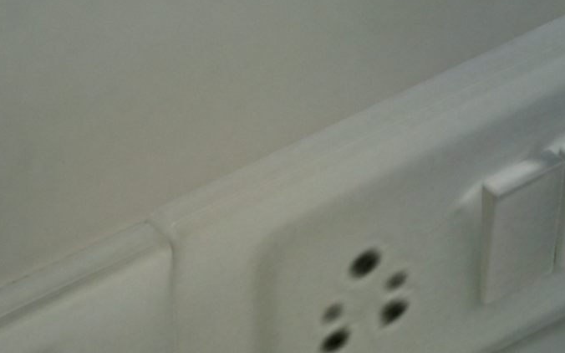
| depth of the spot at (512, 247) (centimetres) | 103.3 |
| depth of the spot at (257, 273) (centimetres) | 98.7 |
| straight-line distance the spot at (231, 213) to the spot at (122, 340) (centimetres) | 3.8 |
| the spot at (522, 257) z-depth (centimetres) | 103.8 |
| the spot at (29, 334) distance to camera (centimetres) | 94.8 |
